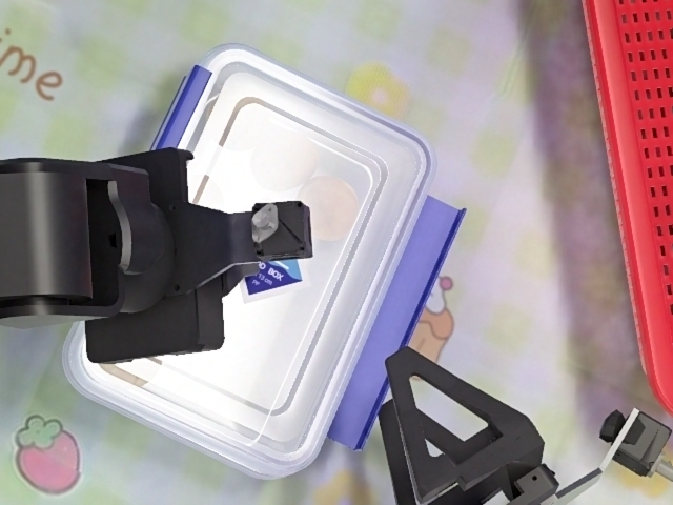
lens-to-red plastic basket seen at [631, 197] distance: 4.5 feet.
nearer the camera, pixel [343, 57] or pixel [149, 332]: Pixel [149, 332].
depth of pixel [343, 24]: 4.8 feet.
